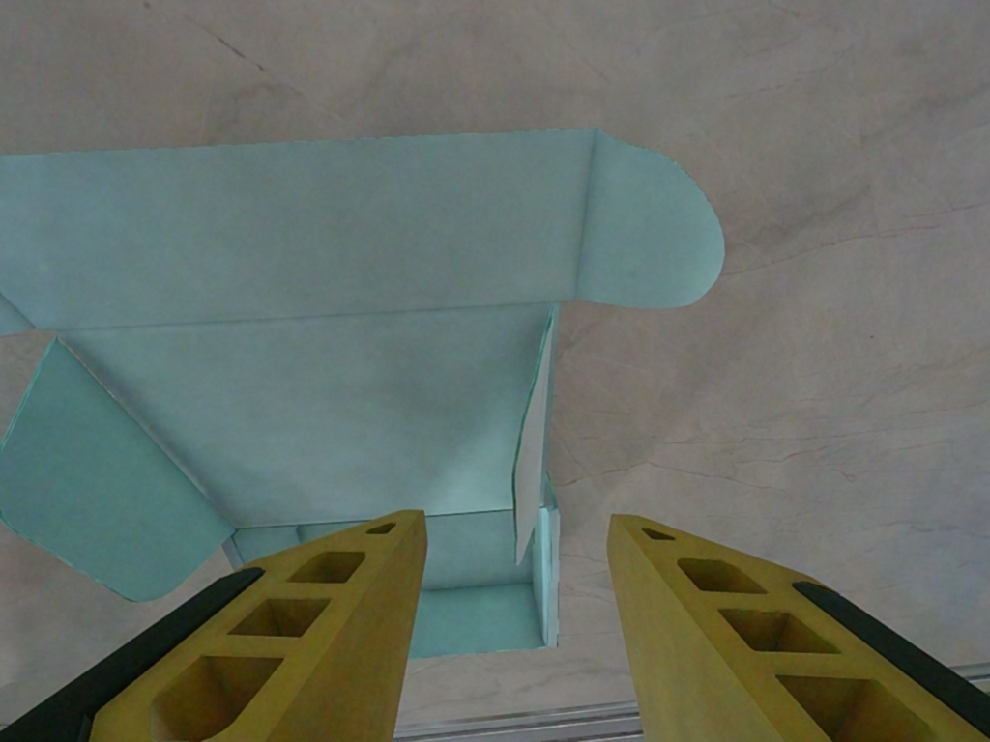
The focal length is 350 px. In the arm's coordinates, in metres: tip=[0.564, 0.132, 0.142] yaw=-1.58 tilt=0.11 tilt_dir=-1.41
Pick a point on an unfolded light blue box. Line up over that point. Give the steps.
Unfolded light blue box: pixel (332, 290)
Going straight down, the gripper lands at: (499, 438)
Error right in the image ≈ -0.045 m
Error up in the image ≈ 0.058 m
Image right, in the arm's axes = (cos(yaw), sin(yaw)) = (cos(-1.58), sin(-1.58)) = (-0.009, -1.000)
Image up, in the arm's axes = (-sin(yaw), cos(yaw)) = (1.000, -0.009)
Move = error right × image right + error up × image up = -0.045 × (-0.009, -1.000) + 0.058 × (1.000, -0.009) = (0.058, 0.044) m
New position = tip + move = (0.564, 0.132) + (0.058, 0.044) = (0.622, 0.176) m
Length of the move = √(0.058² + 0.044²) = 0.073 m
Already lined up (within 0.02 m)? 0.073 ≥ 0.02, so no
